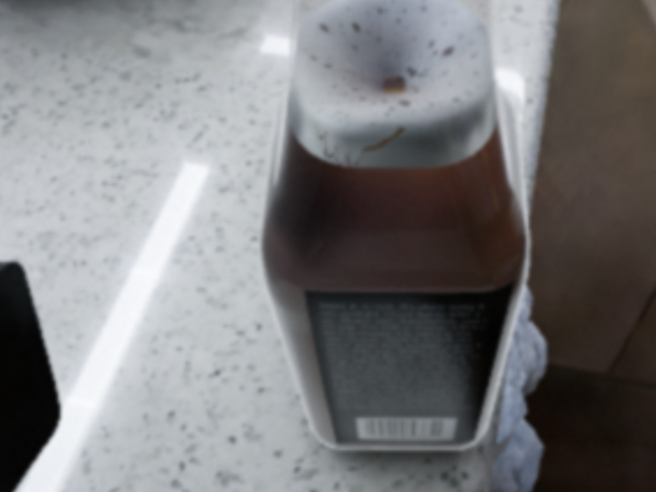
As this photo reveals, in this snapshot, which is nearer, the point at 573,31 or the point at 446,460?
the point at 446,460

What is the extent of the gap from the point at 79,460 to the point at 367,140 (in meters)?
0.19

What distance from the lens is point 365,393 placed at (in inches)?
8.30

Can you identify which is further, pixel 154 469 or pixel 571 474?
pixel 571 474

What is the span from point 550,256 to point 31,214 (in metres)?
0.63

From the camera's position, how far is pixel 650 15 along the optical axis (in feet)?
1.75

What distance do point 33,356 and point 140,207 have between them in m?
0.26

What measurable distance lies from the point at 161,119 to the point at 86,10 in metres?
0.10

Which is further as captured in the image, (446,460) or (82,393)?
(82,393)

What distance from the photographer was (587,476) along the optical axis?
1072 mm

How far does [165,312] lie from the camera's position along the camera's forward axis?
0.30m

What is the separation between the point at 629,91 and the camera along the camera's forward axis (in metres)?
0.60

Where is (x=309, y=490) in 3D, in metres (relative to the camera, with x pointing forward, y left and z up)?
(0.258, 0.005, -0.085)

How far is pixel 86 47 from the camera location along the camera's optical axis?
0.39 metres

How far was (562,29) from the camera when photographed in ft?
1.86

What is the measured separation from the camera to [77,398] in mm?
286

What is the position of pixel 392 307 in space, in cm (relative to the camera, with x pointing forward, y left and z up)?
(16.7, -1.5, -1.4)

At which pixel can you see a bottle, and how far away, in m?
(381, 291), 0.163 m
